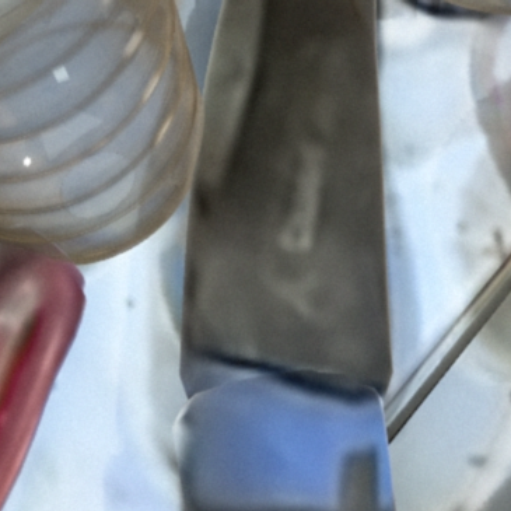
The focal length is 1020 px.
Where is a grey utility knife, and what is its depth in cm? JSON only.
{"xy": [254, 340], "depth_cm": 19.1}
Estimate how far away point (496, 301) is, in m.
0.240
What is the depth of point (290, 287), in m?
0.194
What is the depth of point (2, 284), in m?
0.205
